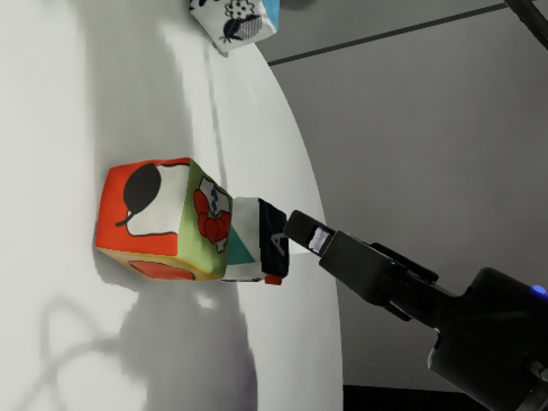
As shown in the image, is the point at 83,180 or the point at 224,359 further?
the point at 224,359

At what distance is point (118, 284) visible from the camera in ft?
1.172

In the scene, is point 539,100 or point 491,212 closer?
point 539,100

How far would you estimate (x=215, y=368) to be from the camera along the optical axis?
485 millimetres

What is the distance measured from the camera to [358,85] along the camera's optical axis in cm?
120.5

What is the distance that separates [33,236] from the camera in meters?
0.287

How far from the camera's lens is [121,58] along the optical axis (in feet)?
1.277

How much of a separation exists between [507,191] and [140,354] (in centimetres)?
103.6

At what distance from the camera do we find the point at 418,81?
3.792 ft

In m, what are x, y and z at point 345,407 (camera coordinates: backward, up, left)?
(-1.412, -0.627, -0.220)

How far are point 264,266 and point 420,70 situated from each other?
90.0 cm

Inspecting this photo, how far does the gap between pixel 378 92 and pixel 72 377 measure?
1.061 metres

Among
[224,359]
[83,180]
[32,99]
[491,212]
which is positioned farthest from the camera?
[491,212]

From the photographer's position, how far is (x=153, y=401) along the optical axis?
38.4 cm

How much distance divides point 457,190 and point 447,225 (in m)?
0.094

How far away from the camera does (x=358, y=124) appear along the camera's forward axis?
48.21 inches

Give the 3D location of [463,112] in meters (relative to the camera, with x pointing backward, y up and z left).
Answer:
(-1.137, 0.227, -0.461)
